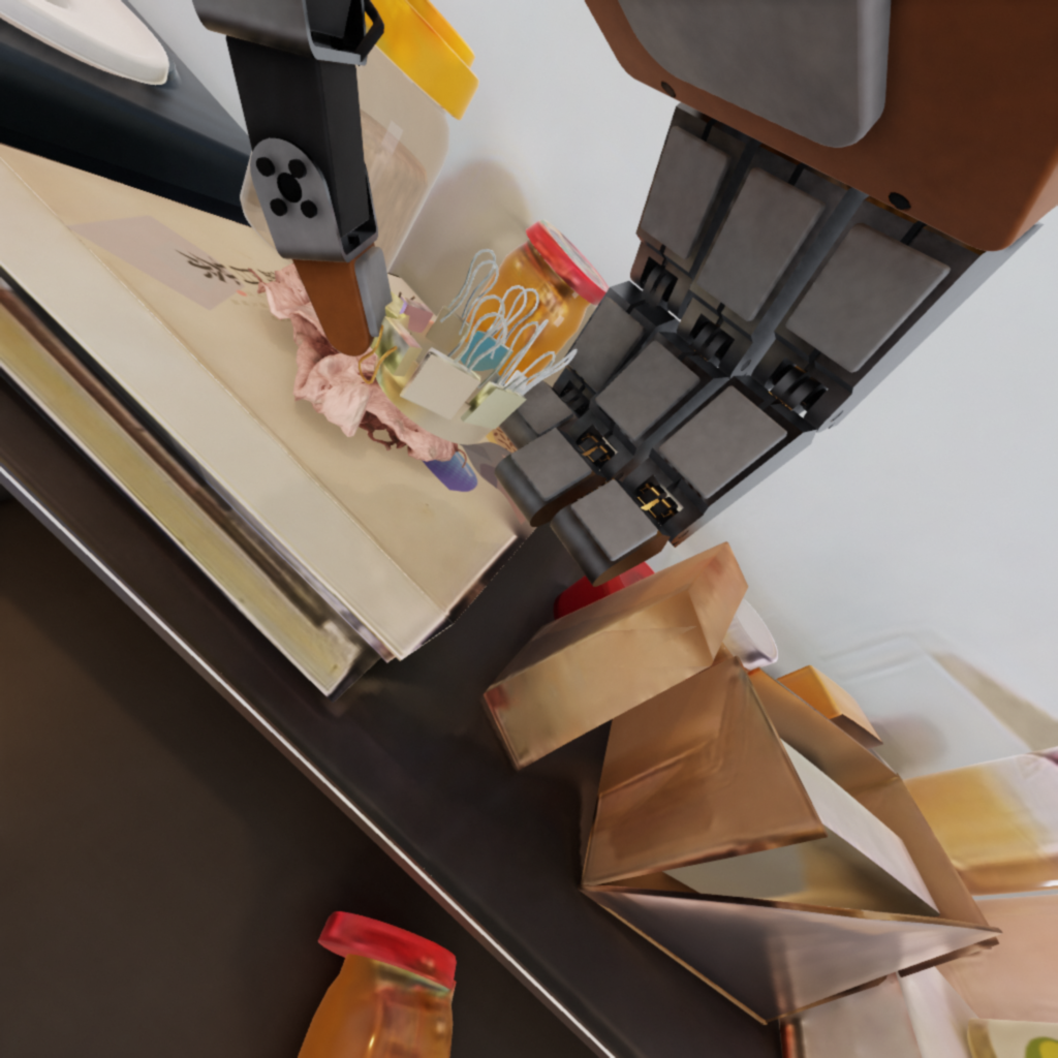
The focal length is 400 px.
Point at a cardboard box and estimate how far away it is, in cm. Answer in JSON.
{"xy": [705, 771], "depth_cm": 22.0}
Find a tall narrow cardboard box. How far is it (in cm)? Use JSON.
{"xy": [589, 650], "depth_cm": 22.6}
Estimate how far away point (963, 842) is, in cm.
34.4
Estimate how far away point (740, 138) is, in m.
0.124
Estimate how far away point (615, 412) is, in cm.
16.4
